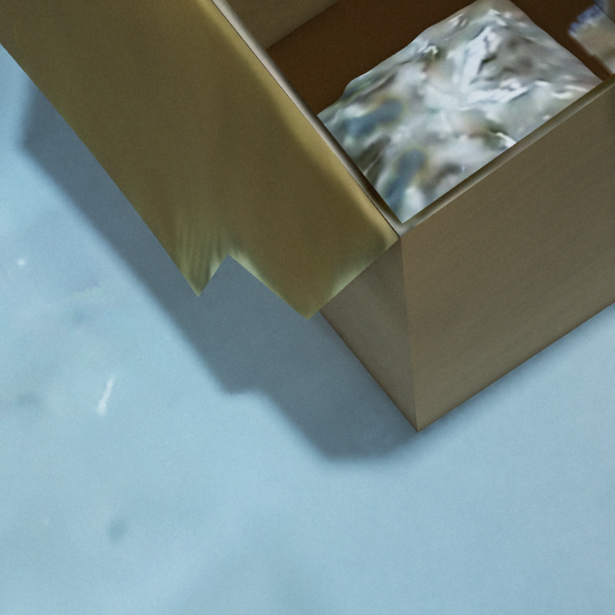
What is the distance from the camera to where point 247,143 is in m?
0.740

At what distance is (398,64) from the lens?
3.969 feet

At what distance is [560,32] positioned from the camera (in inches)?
48.52

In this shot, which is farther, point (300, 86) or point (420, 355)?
point (300, 86)

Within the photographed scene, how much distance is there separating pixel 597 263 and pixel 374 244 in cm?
35.0

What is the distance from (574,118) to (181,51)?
0.246 metres

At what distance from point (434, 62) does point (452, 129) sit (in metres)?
0.084

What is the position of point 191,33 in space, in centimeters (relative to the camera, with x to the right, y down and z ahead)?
(-7.0, -16.6, 73.4)

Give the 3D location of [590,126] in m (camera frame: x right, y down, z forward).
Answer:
(0.165, -0.105, 0.705)

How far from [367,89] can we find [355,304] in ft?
1.078

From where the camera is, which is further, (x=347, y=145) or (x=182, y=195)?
(x=347, y=145)

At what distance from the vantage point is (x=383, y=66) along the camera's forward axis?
1.221m

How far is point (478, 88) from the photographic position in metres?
1.157

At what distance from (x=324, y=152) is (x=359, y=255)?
0.062 meters

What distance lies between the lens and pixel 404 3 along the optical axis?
1.270 m

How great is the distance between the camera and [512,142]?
1.128 m

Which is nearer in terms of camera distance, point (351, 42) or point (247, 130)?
point (247, 130)

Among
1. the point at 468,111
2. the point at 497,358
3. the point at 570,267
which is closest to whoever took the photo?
the point at 570,267

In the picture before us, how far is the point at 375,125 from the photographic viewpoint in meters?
1.153

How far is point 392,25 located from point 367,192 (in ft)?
2.102

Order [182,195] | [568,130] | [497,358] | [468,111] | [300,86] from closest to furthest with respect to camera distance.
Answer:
1. [568,130]
2. [182,195]
3. [497,358]
4. [468,111]
5. [300,86]

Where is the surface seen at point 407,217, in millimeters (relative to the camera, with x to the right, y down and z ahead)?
(92, -83, 1117)

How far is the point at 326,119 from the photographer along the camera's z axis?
1.191 metres
